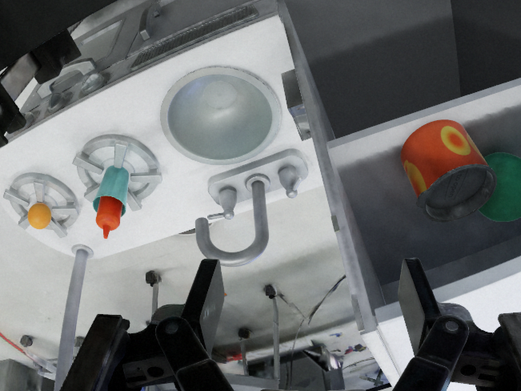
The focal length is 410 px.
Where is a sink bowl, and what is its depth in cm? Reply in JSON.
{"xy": [235, 101], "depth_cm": 60.6}
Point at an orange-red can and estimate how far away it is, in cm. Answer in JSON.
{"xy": [454, 150], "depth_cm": 29.7}
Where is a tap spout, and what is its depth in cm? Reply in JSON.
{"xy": [211, 251], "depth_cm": 50.7}
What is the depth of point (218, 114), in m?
0.613
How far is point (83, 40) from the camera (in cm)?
73.9
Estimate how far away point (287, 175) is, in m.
0.591
